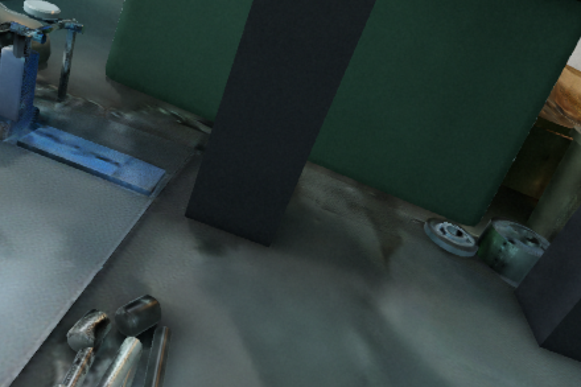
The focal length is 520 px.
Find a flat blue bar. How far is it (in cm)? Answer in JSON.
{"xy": [60, 145], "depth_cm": 82.9}
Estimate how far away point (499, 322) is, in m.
0.854
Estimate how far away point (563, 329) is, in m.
0.810
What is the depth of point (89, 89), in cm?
107.2
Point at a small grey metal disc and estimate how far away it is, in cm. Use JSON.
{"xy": [445, 227], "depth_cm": 104.2}
